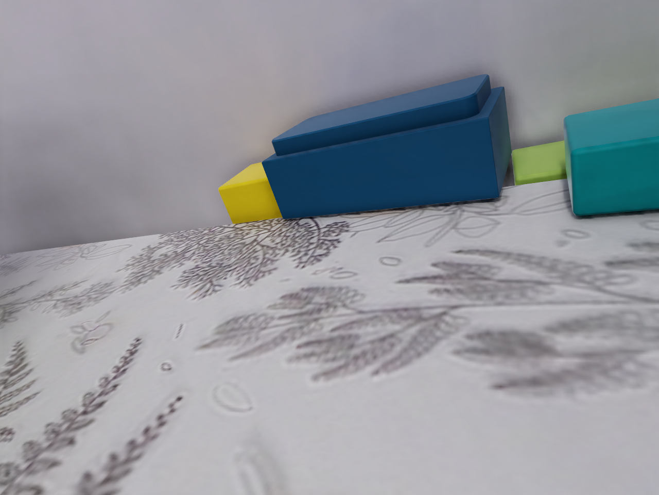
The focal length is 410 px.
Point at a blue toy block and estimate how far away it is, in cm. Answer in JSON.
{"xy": [453, 142], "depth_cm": 9.4}
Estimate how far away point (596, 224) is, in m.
0.08
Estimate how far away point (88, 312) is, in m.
0.11
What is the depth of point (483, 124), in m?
0.09
